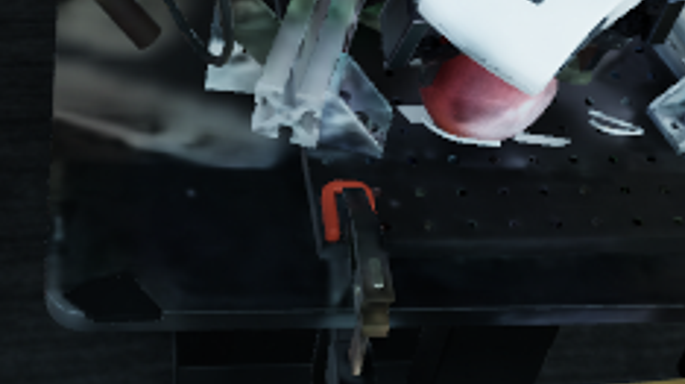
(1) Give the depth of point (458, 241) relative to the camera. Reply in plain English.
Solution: The camera sees point (458, 241) at a depth of 66.5 centimetres.
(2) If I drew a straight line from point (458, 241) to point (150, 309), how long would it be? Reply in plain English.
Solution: Point (458, 241) and point (150, 309) are 17.4 centimetres apart.
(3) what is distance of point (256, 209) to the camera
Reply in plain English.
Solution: The camera's distance to point (256, 209) comes out to 67.8 centimetres.
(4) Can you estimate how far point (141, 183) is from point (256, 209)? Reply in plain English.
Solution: The distance separating point (256, 209) and point (141, 183) is roughly 6.7 centimetres.
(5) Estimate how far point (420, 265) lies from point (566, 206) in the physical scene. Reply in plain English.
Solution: Between point (566, 206) and point (420, 265), the distance is 9.7 centimetres.
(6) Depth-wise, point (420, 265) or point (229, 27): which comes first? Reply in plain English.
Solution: Between point (229, 27) and point (420, 265), the nearer to the camera turns out to be point (229, 27).
